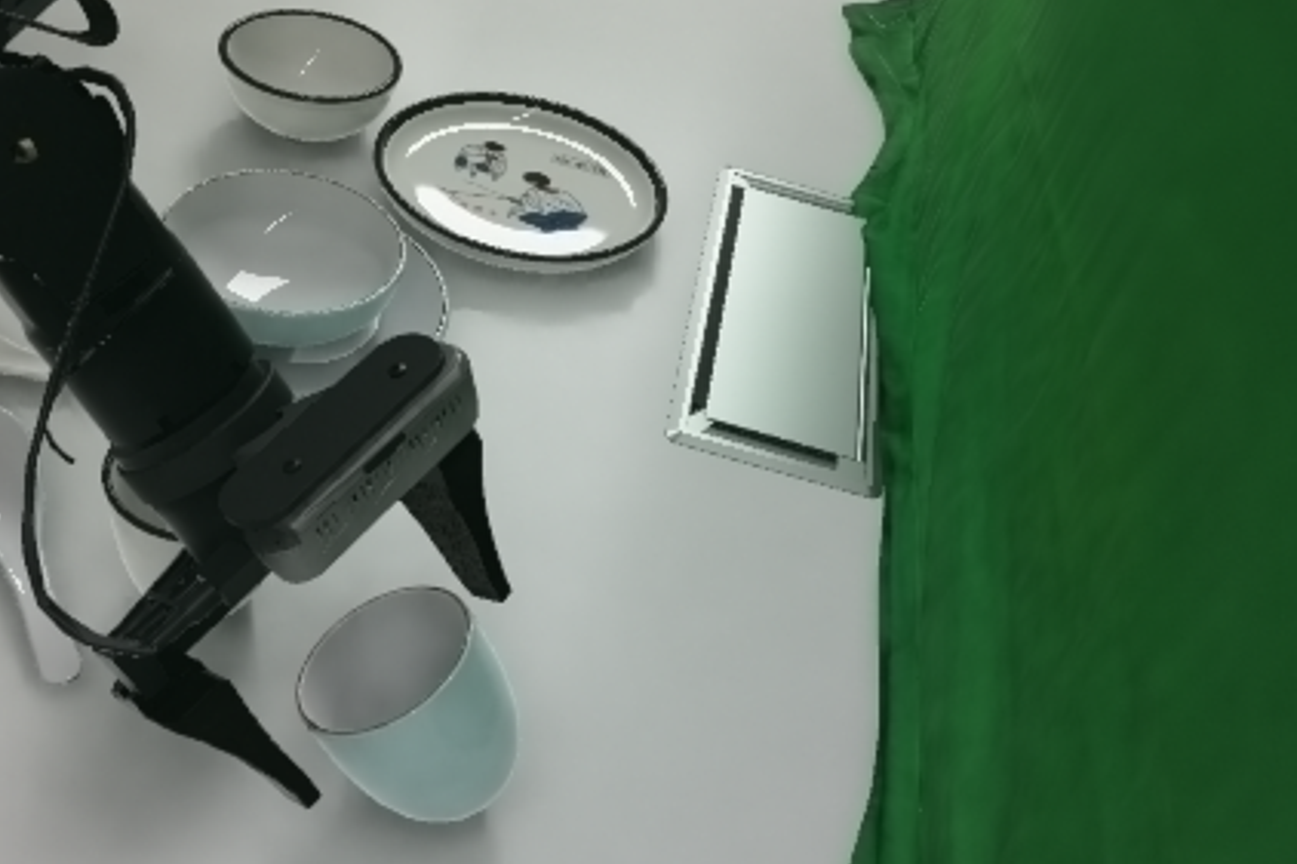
1. Planning a pinch grasp: is the light blue cup at (367, 687) narrower than the 15 cm finger gap?
a. Yes
b. No
a. Yes
2. Tell me if the white bowl at (305, 59) would slide into a 20 cm opening without touching the sides.
a. Yes
b. No
a. Yes
3. between the white plate at (563, 158) and the light blue cup at (367, 687) which is further from camera
a. the white plate
b. the light blue cup
a. the white plate
